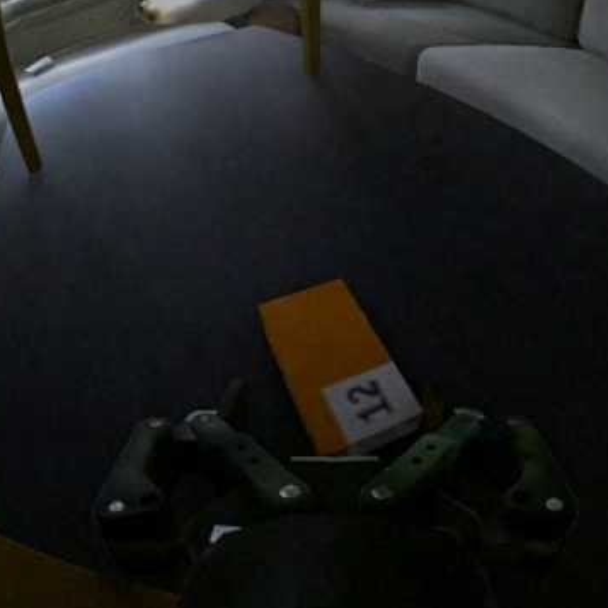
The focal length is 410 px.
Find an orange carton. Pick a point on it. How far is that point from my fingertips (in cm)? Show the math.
Where the fingertips would meet: at (334, 386), depth ≈ 20.6 cm
Orange carton: at (344, 404), depth ≈ 19.1 cm
Forward = object depth - fingertip depth = 19.1 - 20.6 = -1.5 cm
Right of the fingertips ≈ 0.5 cm
Down from the fingertips ≈ 0.5 cm
Distance = √(forward² + right² + down²) = √((-1.5)² + 0.5² + 0.5²) = 1.7 cm
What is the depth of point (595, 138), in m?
0.454
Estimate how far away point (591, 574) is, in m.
0.143
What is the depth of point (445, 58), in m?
0.650
